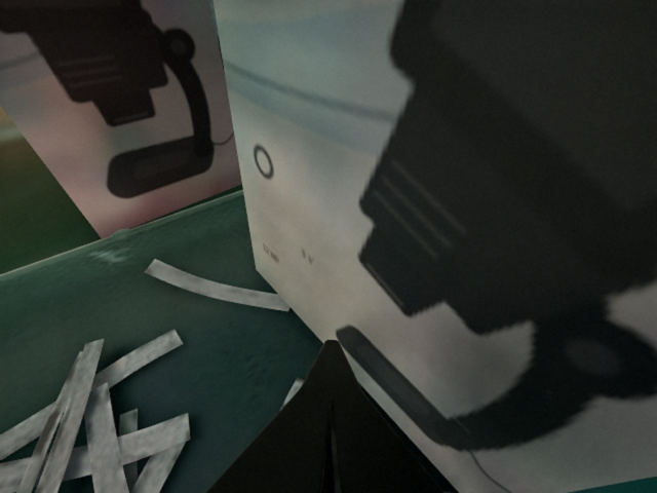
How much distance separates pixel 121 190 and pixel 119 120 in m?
0.04

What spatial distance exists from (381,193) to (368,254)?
2.1cm

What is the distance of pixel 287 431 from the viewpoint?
56 millimetres

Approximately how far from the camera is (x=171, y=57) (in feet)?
0.54

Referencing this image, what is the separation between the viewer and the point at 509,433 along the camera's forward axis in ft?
0.25

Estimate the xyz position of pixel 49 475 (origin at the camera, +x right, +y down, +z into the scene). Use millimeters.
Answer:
(-99, 81, 105)

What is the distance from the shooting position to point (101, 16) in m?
0.14

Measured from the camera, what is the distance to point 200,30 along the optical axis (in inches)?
6.56

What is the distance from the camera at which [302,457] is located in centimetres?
5.0

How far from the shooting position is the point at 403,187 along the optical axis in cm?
6.7

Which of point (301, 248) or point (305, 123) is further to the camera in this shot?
point (301, 248)

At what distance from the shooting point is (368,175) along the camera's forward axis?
73mm

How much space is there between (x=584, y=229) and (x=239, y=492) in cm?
6.4

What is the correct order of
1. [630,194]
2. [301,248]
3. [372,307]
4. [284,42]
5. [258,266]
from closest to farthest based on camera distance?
[630,194], [284,42], [372,307], [301,248], [258,266]

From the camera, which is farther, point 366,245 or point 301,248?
point 301,248

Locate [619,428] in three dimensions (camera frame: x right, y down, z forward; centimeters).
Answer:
(5.3, 3.3, 5.4)

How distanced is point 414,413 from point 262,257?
10.1 centimetres
